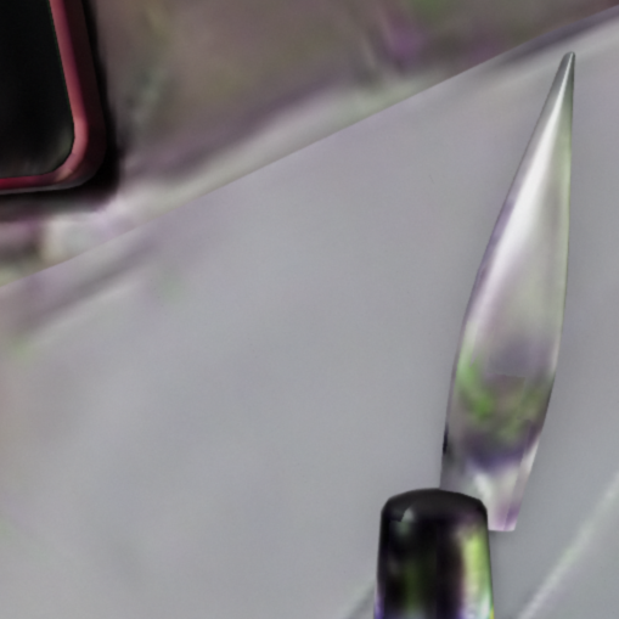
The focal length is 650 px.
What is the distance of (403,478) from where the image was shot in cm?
16.3

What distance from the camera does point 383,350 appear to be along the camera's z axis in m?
0.159

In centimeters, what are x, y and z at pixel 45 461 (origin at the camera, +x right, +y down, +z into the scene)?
(-6.7, 4.0, 17.1)

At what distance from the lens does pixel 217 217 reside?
0.159 m

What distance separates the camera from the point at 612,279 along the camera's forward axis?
0.498 feet

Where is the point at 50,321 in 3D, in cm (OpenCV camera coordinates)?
(-6.1, 0.4, 16.6)

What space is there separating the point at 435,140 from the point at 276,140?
0.117 feet

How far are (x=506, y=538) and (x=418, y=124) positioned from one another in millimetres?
104

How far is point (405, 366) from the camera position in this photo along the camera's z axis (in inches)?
6.25

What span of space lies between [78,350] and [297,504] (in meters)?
0.066

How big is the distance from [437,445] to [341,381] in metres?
0.030

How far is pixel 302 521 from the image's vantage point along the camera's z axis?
167mm

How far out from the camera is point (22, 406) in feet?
0.555

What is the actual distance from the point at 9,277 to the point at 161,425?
4.9cm

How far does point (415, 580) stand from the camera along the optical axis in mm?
116

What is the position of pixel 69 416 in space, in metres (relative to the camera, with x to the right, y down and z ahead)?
(-0.059, 0.028, 0.168)

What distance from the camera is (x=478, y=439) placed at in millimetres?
117

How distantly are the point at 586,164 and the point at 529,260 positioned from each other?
5.1 centimetres
